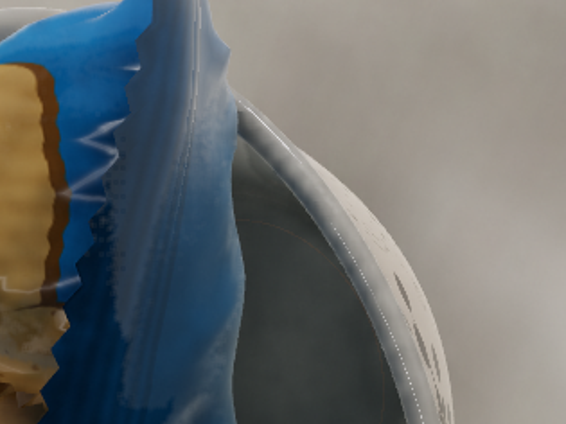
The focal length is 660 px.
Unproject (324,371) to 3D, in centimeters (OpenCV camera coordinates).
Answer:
(0.9, 3.2, 13.2)

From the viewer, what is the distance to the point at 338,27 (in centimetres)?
17.4

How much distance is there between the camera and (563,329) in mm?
143

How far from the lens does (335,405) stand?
0.132 m

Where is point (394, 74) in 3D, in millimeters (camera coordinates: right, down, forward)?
(28, -35, 165)

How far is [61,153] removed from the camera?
0.060 meters

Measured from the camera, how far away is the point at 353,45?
17.1cm

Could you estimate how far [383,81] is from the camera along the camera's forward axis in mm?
167

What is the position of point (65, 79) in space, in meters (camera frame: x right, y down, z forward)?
(-0.017, -0.011, 0.059)

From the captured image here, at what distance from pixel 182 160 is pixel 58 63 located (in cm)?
1.6

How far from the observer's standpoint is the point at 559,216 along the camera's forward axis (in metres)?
0.142

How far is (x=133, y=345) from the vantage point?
0.052 m

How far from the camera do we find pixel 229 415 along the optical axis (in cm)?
7.3
